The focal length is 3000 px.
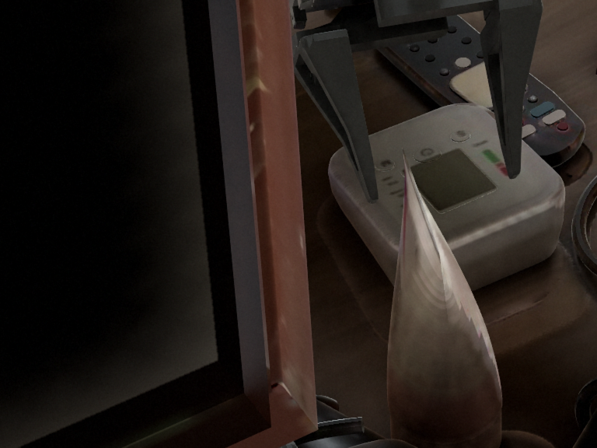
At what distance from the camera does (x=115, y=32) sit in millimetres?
1013

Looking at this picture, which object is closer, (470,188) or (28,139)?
(28,139)

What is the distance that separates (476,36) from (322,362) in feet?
0.80

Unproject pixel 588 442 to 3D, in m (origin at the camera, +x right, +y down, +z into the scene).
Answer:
(0.131, 0.099, 1.355)

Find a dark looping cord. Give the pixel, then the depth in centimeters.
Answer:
(596, 182), 153.1 centimeters

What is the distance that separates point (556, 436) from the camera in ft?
4.64

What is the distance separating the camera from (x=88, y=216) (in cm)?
105.8

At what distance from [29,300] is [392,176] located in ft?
1.51

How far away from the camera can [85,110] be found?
1027mm

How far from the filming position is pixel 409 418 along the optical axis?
4.521ft

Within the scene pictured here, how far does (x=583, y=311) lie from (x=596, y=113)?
14.8 cm

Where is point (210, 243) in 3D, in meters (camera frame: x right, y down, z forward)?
(-0.032, 0.007, 1.099)

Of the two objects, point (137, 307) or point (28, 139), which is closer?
point (28, 139)

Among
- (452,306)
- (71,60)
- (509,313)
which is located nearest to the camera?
(71,60)

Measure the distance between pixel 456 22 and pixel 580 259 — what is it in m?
0.18

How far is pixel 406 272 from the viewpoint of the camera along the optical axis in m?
1.33

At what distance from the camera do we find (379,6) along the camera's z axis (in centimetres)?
131.7

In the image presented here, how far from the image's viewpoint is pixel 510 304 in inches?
58.31
